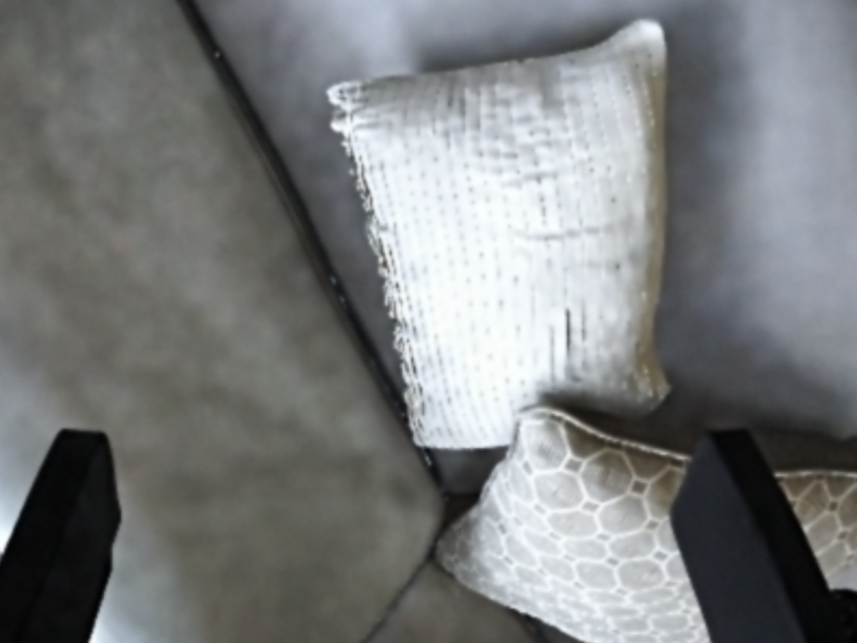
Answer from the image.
Project the fingertip-to-cream ribbed pillow at [529, 221] vector onto the approach axis: how long is it (mm)? Reply in plain English.
Projected onto the approach axis, the distance from the fingertips to the cream ribbed pillow at [529, 221] comes to 341 mm.
fingers to the surface at [633, 115] how far
Use mm. Reply in plain English.
The gap between the jaw tips and the surface at [633, 115] is about 390 mm.
The cream ribbed pillow at [529, 221]: left or right of the hand? Reply in plain English.
To bring the tool in line with the cream ribbed pillow at [529, 221], nudge it right.
Tell the distance of the fingers tips to the surface at [546, 213]. Use mm. Reply in plain English.
The Euclidean distance from the gripper fingertips to the surface at [546, 213] is 381 mm.
Is the gripper pointing at the surface at [494, 113] tightly enough, meaning within 40 mm?
no
Would the hand remain short of the surface at [494, 113] following a 300 mm forward move along its axis?
yes
